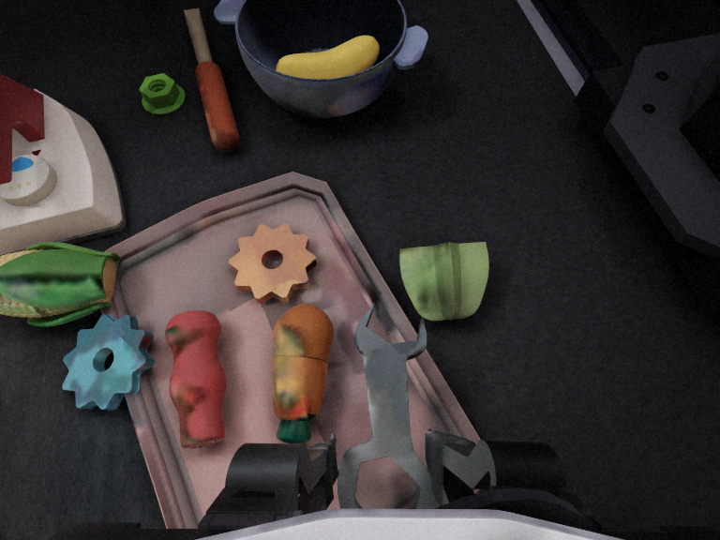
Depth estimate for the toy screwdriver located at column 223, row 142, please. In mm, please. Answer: 298 mm
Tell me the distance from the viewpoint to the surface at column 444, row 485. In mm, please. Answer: 157 mm
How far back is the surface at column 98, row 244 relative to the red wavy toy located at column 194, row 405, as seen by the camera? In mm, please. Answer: 68 mm
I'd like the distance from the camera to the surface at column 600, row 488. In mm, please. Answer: 223 mm
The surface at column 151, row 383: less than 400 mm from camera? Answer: yes
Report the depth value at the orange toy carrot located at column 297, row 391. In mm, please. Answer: 211 mm
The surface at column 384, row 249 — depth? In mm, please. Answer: 281 mm
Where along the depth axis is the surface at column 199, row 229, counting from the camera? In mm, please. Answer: 278 mm
